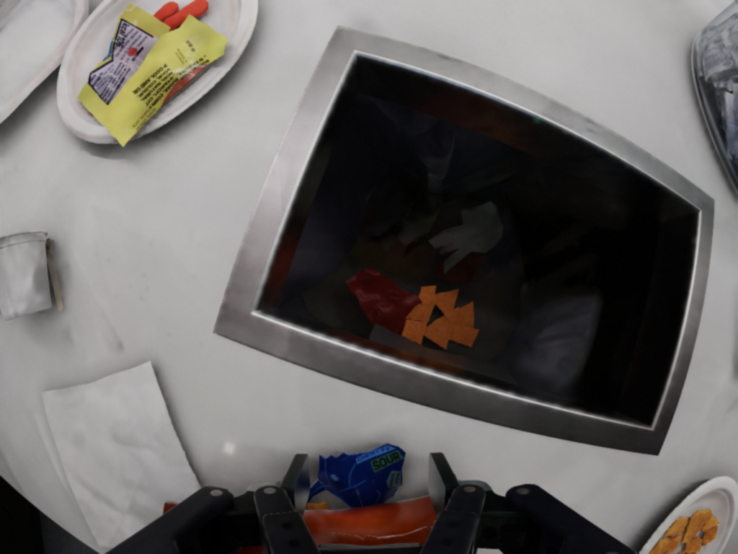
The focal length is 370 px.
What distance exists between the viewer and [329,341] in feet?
0.579

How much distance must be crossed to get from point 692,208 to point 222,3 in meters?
0.345

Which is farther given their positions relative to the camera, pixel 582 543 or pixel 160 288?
pixel 160 288

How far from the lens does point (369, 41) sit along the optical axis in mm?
185

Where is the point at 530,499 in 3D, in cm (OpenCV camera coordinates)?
(5.4, 7.4, 10.0)

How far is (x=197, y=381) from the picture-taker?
0.575 ft

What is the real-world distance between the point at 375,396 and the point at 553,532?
0.358ft

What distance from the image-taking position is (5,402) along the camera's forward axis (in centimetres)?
17.0

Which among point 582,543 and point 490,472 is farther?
point 490,472

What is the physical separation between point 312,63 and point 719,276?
311 mm

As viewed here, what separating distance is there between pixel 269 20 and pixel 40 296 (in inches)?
8.49

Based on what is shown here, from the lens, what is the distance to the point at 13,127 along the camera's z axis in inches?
7.10

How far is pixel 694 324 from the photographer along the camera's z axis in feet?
0.593

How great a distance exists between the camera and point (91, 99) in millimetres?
167

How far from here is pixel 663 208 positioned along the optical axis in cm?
20.8

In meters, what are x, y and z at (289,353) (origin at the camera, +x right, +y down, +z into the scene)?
(-0.039, 0.038, 0.176)

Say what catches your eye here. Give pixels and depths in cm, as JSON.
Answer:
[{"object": "flat white napkin", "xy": [119, 449], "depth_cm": 16.7}, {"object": "torn yellow wrapper", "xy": [166, 59], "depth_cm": 16.0}, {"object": "blue crumpled wrapper", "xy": [362, 475], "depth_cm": 16.1}, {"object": "crumpled red wrapper", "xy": [386, 301], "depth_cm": 51.4}]

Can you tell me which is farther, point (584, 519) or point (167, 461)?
point (167, 461)
